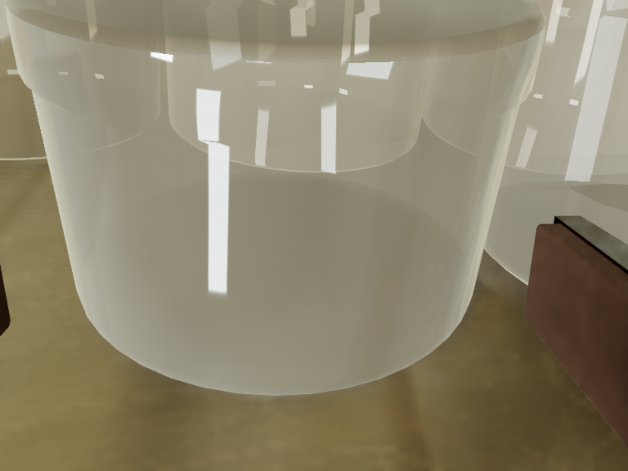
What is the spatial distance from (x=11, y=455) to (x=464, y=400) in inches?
3.33

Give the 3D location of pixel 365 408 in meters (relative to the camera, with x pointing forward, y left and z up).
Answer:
(0.117, -0.010, -0.034)

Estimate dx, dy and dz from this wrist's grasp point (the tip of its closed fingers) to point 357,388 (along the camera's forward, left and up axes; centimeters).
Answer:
(3.6, -1.5, -2.6)

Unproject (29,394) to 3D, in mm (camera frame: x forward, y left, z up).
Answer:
(116, 55, -31)

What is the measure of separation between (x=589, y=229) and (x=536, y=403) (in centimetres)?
5.1

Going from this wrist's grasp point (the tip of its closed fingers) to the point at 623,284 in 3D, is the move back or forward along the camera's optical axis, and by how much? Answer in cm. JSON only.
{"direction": "back", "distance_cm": 2.0}

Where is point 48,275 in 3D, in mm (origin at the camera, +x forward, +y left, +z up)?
(144, 64, -10)

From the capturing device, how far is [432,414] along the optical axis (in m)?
0.116

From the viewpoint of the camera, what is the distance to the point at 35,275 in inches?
5.69

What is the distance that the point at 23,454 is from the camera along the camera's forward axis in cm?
10.6

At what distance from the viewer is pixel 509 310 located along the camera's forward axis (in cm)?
13.7

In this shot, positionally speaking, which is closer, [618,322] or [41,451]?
[618,322]

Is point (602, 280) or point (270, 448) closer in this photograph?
point (602, 280)

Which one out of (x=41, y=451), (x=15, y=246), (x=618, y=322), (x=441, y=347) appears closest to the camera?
(x=618, y=322)

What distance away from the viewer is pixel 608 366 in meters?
0.066

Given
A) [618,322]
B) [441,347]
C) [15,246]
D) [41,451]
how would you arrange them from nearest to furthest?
[618,322] → [41,451] → [441,347] → [15,246]

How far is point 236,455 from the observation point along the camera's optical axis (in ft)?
0.355

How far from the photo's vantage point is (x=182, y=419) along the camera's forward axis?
0.114 m

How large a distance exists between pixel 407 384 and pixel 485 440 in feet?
0.060

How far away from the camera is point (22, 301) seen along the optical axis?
136 mm

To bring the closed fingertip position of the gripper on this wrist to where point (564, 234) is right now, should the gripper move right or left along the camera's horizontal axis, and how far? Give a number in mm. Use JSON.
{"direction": "right", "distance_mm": 39}

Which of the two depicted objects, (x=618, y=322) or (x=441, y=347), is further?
(x=441, y=347)

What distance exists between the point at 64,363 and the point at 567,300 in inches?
3.83

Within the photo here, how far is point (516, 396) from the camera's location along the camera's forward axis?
119 mm

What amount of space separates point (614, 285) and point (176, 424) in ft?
0.269

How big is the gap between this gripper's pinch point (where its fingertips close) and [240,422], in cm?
4.3

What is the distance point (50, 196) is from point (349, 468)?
0.123m
